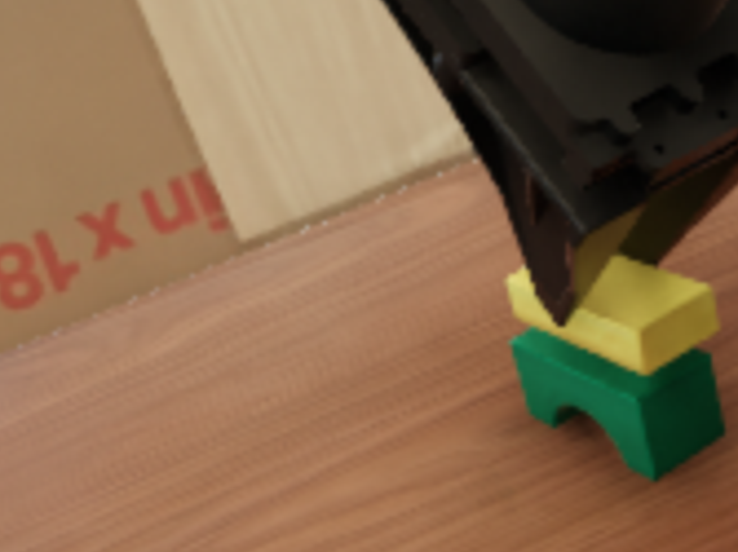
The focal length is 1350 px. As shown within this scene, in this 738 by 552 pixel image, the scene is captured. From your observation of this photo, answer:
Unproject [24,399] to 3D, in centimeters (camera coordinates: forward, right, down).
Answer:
(55.2, -14.1, 5.1)

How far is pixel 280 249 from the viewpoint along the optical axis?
61.4 cm

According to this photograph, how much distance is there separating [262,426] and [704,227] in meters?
0.185

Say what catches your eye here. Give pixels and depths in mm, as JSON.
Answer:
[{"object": "yellow rectangular block", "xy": [660, 328], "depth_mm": 370}]

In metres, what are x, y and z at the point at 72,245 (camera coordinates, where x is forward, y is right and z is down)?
(0.654, -0.143, -0.015)

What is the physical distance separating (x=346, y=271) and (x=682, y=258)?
0.474ft

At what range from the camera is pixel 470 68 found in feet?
1.098

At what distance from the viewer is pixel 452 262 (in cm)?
55.3

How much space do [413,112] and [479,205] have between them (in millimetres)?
104

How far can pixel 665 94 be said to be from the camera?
12.46 inches

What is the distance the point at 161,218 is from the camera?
661mm

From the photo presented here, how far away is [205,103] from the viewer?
666 millimetres

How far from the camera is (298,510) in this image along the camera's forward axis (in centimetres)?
42.8

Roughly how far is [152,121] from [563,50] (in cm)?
38.2

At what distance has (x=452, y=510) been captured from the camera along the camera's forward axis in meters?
0.405
